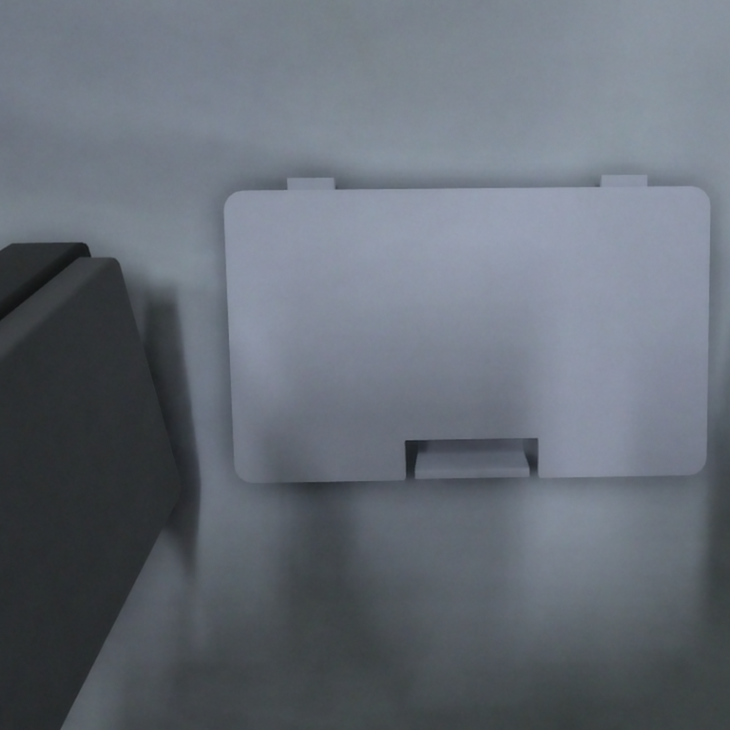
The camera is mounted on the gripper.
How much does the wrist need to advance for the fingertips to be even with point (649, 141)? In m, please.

Looking down the gripper's axis, the fingertips are behind point (649, 141) by 0.018 m.

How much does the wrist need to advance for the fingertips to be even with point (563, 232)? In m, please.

Looking down the gripper's axis, the fingertips are behind point (563, 232) by 0.011 m.

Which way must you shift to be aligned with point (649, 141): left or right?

The lateral correction needed for point (649, 141) is to the right.

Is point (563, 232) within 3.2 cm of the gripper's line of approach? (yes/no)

Yes

